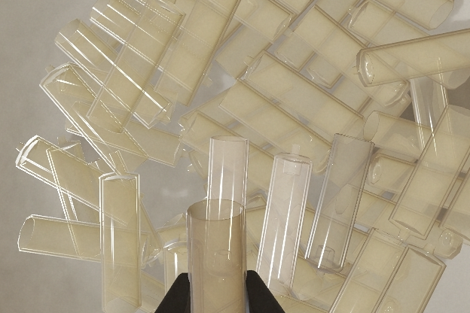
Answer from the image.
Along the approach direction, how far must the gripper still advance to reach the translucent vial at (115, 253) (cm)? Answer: 3.2
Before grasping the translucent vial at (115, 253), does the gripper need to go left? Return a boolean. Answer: True
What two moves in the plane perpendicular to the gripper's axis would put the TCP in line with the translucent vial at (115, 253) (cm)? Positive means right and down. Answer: [-3.6, 1.4]
